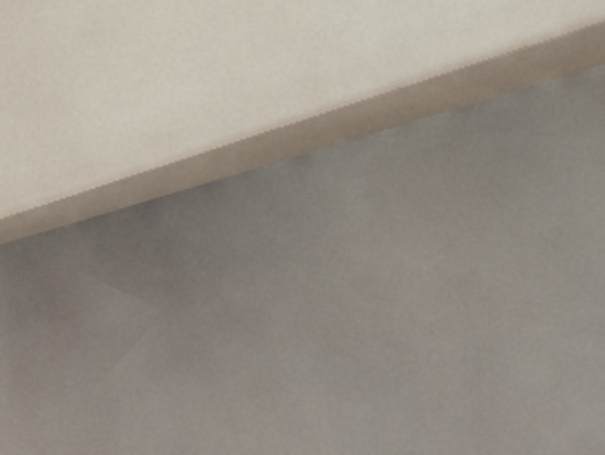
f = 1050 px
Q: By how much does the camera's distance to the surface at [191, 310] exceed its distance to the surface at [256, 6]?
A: 4.4 cm, approximately.
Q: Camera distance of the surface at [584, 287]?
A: Estimated at 17.3 cm.
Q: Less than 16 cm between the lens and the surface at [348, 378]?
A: No.
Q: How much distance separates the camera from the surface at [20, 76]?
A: 23.0 cm.
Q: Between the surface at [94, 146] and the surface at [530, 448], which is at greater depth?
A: the surface at [94, 146]
